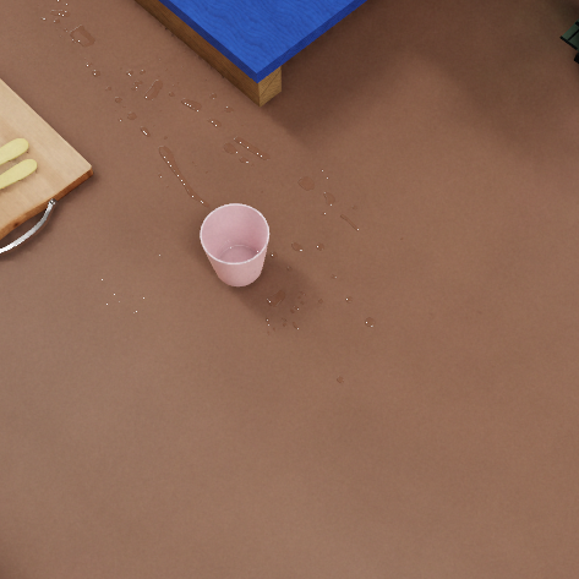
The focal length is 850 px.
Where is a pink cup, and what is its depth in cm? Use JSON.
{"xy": [228, 236], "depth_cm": 102.1}
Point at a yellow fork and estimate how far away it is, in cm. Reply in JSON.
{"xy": [21, 173], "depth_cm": 104.6}
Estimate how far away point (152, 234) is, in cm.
104.5
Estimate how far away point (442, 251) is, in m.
1.061
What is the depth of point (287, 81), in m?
1.165
